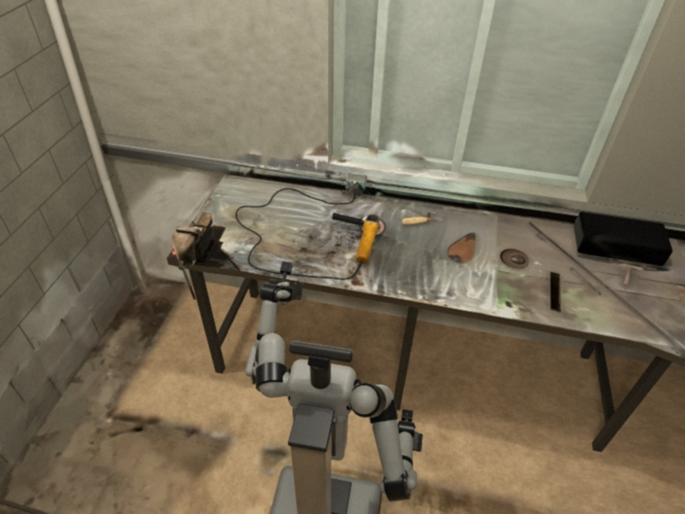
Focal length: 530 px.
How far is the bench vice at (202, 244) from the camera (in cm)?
232.6
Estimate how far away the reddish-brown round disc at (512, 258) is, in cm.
246.1
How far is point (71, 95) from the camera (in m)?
2.610
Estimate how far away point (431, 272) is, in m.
2.325
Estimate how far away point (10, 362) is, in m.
2.498
